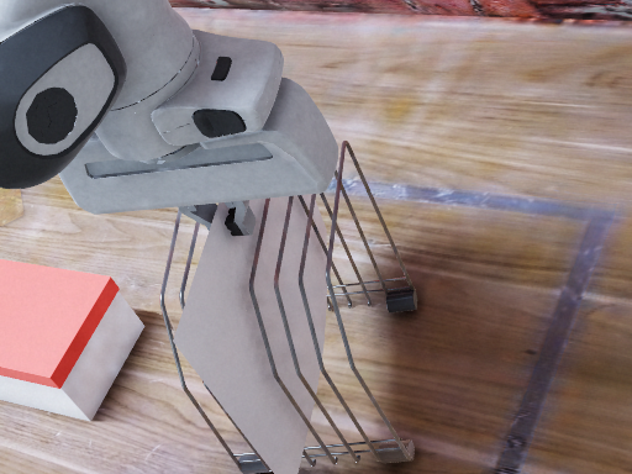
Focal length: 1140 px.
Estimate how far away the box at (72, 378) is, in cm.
109.0
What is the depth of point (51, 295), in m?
1.10
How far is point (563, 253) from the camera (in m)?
1.03
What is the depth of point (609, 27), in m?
1.20
